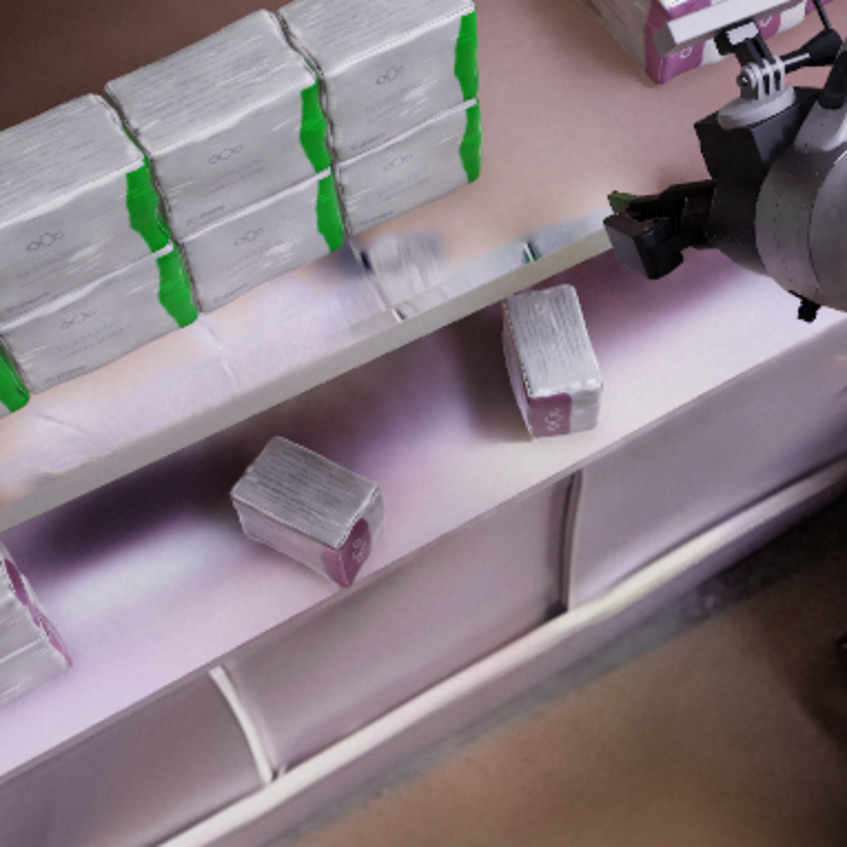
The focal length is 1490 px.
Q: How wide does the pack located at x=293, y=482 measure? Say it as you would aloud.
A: five inches
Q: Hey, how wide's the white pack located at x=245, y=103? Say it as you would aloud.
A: four inches
